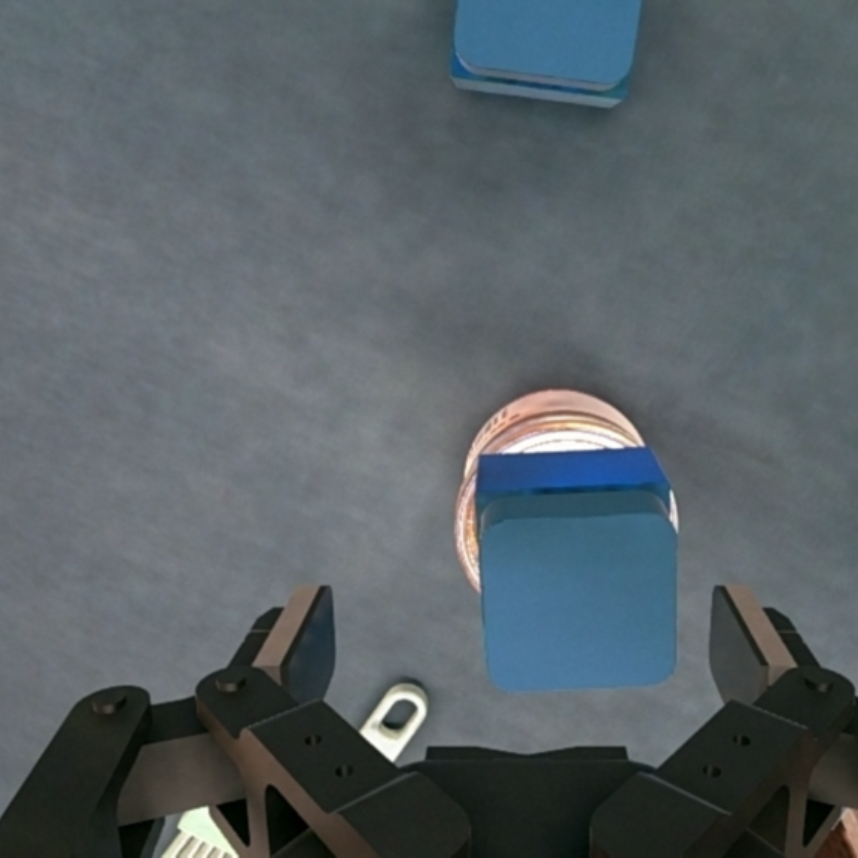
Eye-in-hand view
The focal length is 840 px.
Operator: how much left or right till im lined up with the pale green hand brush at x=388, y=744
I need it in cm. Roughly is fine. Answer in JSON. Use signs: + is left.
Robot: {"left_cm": 6}
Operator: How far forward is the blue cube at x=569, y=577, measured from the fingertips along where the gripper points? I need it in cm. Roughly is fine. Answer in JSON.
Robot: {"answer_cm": 5}
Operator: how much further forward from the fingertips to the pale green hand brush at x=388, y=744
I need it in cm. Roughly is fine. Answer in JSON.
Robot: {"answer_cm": 17}
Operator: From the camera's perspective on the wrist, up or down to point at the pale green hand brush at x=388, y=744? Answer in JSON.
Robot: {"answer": "down"}
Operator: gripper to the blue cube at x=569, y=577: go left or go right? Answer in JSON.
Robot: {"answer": "right"}
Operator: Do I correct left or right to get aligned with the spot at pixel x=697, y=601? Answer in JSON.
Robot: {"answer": "right"}
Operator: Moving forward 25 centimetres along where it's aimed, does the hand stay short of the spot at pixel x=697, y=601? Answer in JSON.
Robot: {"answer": false}
